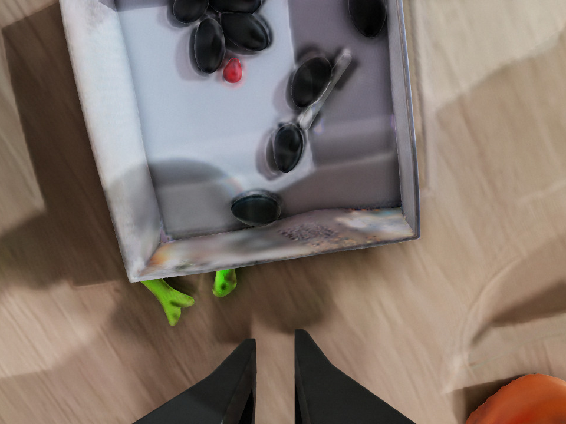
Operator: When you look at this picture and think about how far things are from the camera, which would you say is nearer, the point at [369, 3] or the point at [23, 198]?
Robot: point at [369, 3]
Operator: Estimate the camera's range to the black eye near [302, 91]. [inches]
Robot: 6.3
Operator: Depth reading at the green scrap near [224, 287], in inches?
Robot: 6.9
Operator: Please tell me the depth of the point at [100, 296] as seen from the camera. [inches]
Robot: 7.2
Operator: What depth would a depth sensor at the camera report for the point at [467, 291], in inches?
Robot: 7.1
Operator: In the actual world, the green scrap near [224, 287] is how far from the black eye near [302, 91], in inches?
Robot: 2.3
